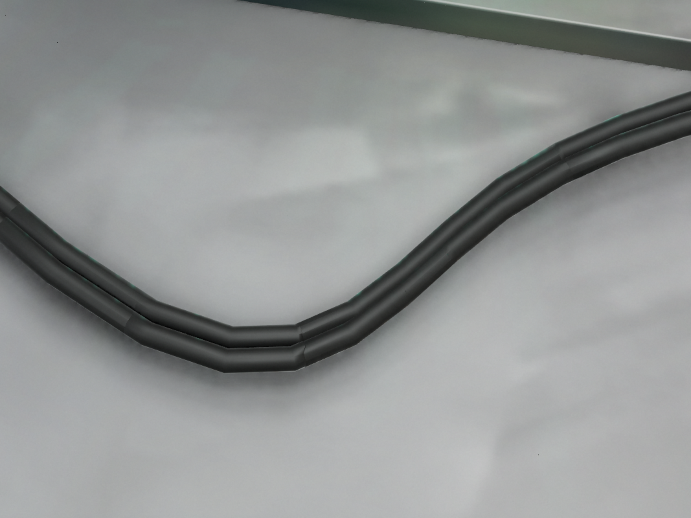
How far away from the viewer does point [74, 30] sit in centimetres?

Approximately 60.8 cm.

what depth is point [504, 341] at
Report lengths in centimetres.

Looks like 57.2 cm.

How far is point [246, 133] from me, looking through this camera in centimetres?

59.6 cm from the camera.

